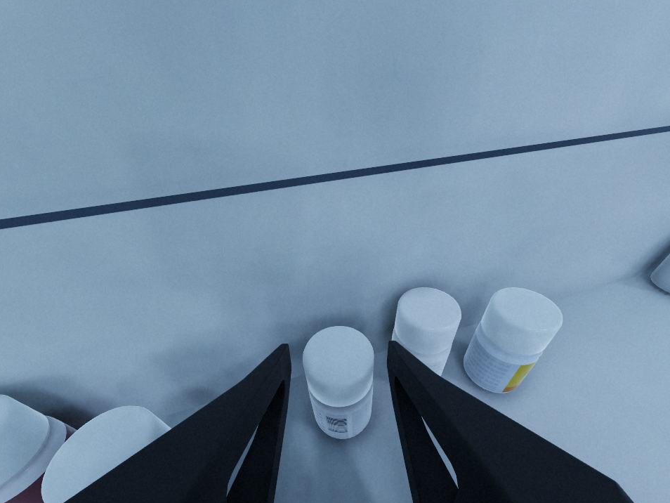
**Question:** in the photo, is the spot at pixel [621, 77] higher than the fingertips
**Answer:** Yes

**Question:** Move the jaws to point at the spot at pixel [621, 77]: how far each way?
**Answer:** Right 10.5 cm, up 10.2 cm

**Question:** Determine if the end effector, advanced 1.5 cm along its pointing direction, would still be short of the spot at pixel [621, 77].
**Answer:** Yes

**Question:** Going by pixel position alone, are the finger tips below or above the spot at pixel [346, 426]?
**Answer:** Above

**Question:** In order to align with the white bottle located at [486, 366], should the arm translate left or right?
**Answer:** Right

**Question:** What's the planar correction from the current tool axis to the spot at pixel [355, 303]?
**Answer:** Right 0.9 cm, up 1.1 cm

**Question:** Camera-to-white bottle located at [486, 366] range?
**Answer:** 13.5 cm

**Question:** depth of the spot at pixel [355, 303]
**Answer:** 13.0 cm

